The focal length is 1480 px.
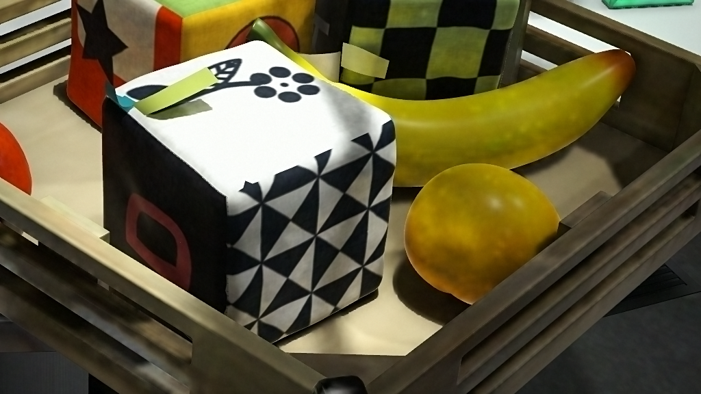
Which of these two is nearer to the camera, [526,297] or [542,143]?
[526,297]

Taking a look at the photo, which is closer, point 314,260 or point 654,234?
point 314,260

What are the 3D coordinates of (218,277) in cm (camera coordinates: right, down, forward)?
(-4.5, 2.8, 50.7)

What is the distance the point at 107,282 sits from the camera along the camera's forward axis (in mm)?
499

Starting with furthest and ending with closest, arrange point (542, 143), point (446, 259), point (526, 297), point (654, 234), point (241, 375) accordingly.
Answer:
point (542, 143), point (654, 234), point (446, 259), point (526, 297), point (241, 375)

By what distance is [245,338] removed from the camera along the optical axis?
0.47 meters

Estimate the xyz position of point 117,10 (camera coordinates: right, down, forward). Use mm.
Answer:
(-97, -77, 613)

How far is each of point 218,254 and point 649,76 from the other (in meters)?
0.27

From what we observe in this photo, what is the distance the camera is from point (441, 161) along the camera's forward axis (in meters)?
0.63

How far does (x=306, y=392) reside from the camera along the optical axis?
1.494 ft

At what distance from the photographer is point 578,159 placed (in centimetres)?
67.7

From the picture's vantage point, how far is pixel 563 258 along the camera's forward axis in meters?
0.53

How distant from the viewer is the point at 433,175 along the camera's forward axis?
629 mm

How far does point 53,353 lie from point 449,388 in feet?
2.36

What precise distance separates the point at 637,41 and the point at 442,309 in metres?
0.18

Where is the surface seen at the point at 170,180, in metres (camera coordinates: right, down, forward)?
(-0.062, -0.006, 0.508)

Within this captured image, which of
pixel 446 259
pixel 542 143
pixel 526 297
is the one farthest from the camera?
pixel 542 143

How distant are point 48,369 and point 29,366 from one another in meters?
0.02

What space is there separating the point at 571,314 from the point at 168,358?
0.527 feet

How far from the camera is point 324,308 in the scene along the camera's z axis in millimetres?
552

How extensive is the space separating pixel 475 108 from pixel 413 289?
9.7cm

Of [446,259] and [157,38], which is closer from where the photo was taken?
[446,259]

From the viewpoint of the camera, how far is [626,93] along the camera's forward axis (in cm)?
69.2
